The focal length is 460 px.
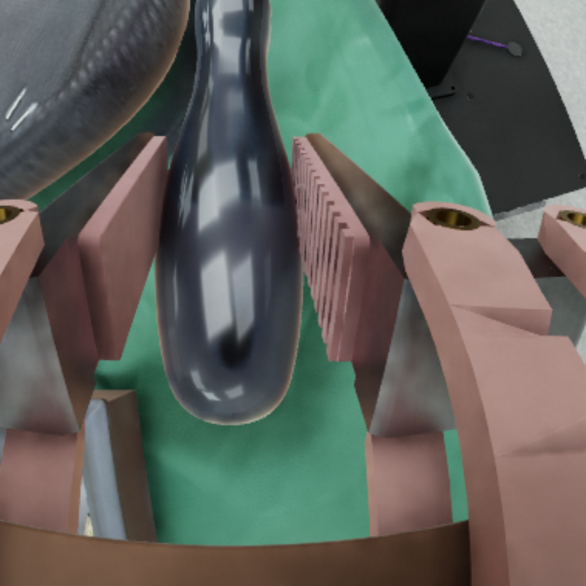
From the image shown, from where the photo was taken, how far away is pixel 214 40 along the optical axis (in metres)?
0.100

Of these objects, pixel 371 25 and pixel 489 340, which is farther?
pixel 371 25

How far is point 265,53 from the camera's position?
0.345 ft

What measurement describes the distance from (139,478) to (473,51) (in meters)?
0.757

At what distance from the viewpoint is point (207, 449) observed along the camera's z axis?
0.167m

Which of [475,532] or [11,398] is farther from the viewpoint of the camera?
[11,398]

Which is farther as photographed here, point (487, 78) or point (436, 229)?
point (487, 78)

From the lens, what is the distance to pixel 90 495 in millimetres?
130

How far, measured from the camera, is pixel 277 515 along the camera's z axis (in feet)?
0.545

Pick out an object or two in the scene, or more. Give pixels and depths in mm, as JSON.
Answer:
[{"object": "black screwdriver", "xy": [241, 272], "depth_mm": 87}]

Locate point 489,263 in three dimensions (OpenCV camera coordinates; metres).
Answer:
(0.017, -0.002, 0.037)

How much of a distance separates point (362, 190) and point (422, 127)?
0.393 feet

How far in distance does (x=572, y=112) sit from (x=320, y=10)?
109.7 centimetres

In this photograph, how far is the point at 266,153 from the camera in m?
0.094

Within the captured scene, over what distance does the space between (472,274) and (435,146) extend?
0.491 ft

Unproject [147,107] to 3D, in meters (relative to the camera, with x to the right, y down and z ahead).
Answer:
(-0.060, -0.076, 0.171)

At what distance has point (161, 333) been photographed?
9.2 cm

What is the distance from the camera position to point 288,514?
166 millimetres
